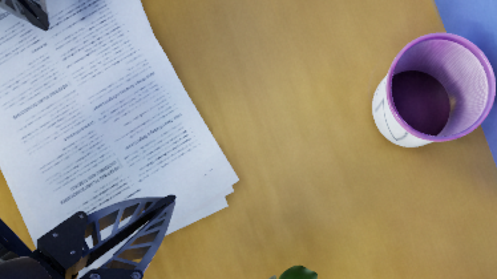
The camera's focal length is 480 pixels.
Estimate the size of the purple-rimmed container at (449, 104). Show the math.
Real span ≈ 11.0 cm
Opposite edges: (373, 99), (494, 76)
Span in pixels = √((494 − 373)² + (99 − 76)²) = 123 px
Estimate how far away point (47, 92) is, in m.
0.492
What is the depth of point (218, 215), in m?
0.485
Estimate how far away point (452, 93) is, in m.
0.469
